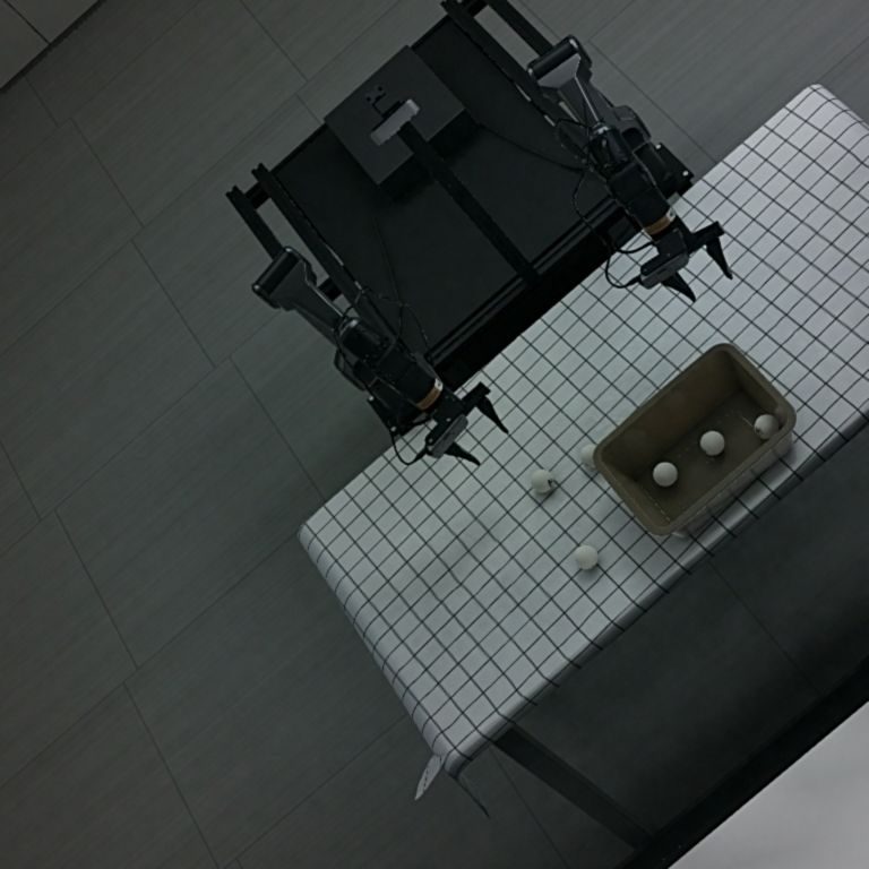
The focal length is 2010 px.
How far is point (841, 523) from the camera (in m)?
4.030
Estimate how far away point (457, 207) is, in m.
3.916
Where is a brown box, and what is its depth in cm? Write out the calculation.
Position in the image: (686, 413)
Edges: (625, 504), (769, 381)
Apparent size = √((769 − 625)² + (504 − 381)²) = 189 px
True size ≈ 30.6 cm
Depth = focal length × true size ÷ apparent size = 2010 × 30.6 ÷ 189 = 325.4 cm
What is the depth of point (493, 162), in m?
3.925
